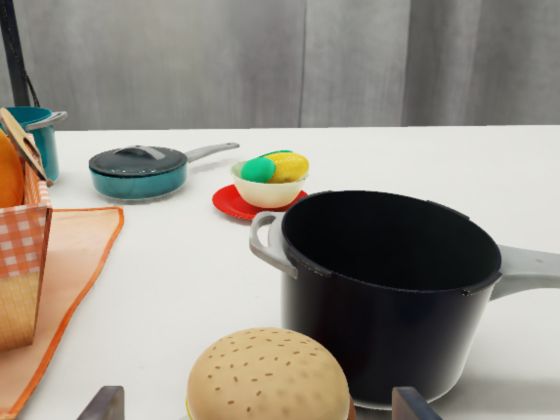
| the frying pan at [153, 186] distance from viewpoint | 51.2 cm |
| the cream bowl at [252, 194] camera depth | 47.3 cm |
| the spot at [64, 105] vs the black pot at [417, 319] closest | the black pot at [417, 319] |
